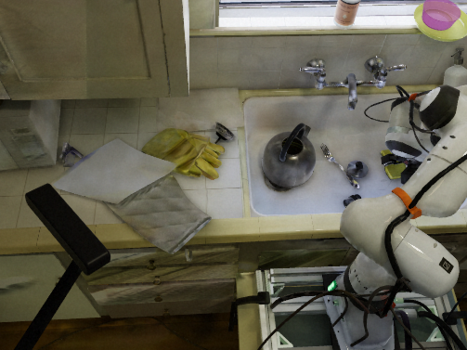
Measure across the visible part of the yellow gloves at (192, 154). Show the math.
True span ≈ 25.0 cm
Endpoints: (145, 143), (221, 161)
Span in pixels = sqrt((221 - 145)^2 + (161 - 143)^2) = 78 px
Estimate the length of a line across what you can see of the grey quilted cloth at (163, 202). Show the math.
True span ≈ 19.0 cm
Endpoints: (135, 230), (180, 187)
Span in pixels = sqrt((180 - 135)^2 + (230 - 187)^2) = 62 px
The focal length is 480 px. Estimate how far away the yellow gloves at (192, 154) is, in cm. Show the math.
Distance = focal length * true span / span in pixels = 480 * 25.0 / 78 = 153.8 cm
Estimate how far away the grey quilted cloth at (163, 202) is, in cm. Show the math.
Distance = focal length * true span / span in pixels = 480 * 19.0 / 62 = 147.1 cm
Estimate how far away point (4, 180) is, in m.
1.471
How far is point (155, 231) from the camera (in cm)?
136.8
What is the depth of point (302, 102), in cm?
176.1
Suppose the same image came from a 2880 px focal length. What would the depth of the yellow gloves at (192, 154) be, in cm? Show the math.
Distance = focal length * true span / span in pixels = 2880 * 25.0 / 78 = 923.1 cm
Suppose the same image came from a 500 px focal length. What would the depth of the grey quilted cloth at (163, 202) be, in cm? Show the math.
Distance = focal length * true span / span in pixels = 500 * 19.0 / 62 = 153.2 cm
